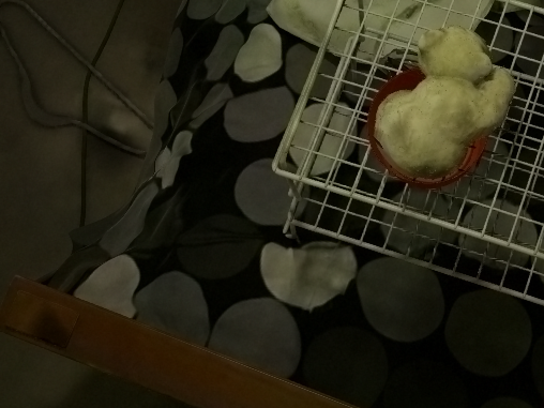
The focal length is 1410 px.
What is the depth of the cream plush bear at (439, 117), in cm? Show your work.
Physical span ≈ 14.7 cm
Endpoints: (404, 175), (485, 42)
Apparent span = √((485 - 404)² + (175 - 42)²) = 156 px
Distance = focal length × physical span / apparent span = 1410 × 14.7 / 156 = 132.9 cm
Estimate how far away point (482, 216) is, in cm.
171.9
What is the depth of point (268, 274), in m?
1.70
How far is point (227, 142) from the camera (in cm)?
179.3
